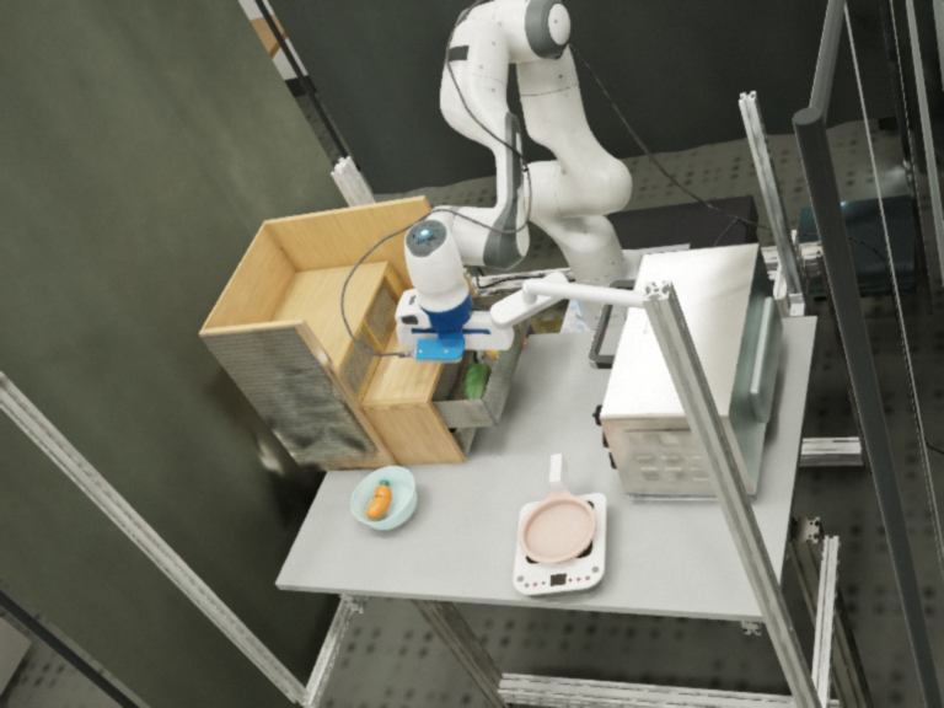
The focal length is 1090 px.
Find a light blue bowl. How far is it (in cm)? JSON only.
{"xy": [407, 483], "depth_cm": 202.1}
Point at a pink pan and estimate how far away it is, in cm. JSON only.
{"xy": [564, 513], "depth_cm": 180.8}
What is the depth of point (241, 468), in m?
2.152
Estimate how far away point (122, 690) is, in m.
3.149
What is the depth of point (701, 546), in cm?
170.6
